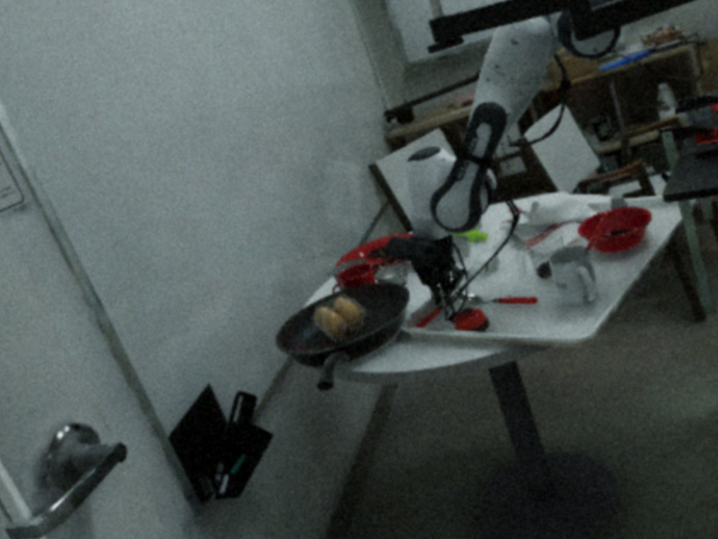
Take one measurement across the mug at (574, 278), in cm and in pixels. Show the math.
True span ≈ 12.3 cm
Endpoints: (566, 247), (582, 304)
Span in pixels = sqrt((582 - 566)^2 + (304 - 247)^2) = 59 px
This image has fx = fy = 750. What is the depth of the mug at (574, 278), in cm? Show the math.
Depth = focal length * true span / span in pixels = 750 * 12.3 / 59 = 156.4 cm
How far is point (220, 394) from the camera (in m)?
1.711
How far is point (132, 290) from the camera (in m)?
1.497
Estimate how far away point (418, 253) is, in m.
1.480
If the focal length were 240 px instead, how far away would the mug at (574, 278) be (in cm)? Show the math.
Depth = focal length * true span / span in pixels = 240 * 12.3 / 59 = 50.0 cm
